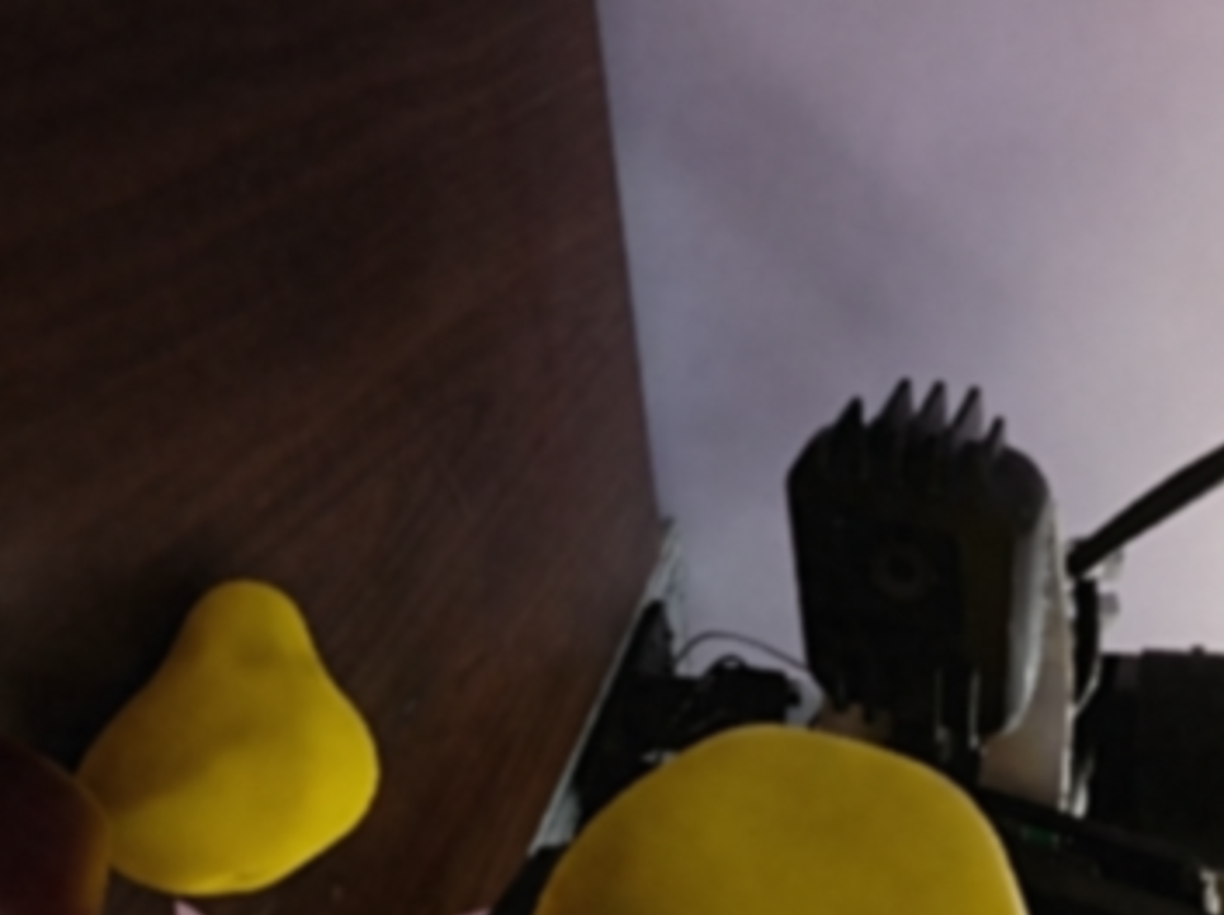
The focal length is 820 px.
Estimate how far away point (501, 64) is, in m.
0.410
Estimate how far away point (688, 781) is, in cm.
6.2
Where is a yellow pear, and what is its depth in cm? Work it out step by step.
Pixel: (234, 715)
Edge pixels: (160, 665), (283, 873)
Span in the image = √((283 − 160)² + (873 − 665)²) = 242 px
Physical span ≈ 6.6 cm
Distance from the camera = focal length × physical span ÷ span in the image = 820 × 6.6 ÷ 242 = 22.4 cm
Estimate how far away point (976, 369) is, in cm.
67.8
